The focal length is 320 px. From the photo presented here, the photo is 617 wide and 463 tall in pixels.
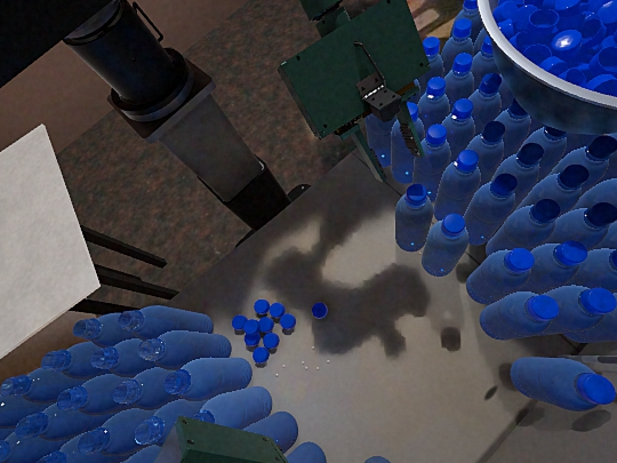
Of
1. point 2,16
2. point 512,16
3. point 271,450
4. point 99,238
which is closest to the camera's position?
point 271,450

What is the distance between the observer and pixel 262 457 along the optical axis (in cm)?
24.6

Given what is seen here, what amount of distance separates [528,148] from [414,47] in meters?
0.219

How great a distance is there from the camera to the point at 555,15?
0.332 metres

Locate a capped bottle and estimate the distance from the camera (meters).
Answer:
(494,282), 0.422 meters

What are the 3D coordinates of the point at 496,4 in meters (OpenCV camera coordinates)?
(0.245, -0.297, 0.394)

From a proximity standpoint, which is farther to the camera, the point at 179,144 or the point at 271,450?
the point at 179,144

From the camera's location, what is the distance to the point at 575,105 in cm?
31.4

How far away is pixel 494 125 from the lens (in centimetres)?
44.2

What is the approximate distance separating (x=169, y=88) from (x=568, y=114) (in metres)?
0.543

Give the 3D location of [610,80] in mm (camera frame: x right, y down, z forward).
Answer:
(307, -154, 303)

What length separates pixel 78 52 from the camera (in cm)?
43.5

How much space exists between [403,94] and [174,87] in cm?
35.8

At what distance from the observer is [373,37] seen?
332 mm

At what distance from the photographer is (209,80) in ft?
1.734

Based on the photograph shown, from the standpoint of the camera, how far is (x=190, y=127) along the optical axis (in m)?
0.570

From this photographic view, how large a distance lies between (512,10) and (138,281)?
162.8cm
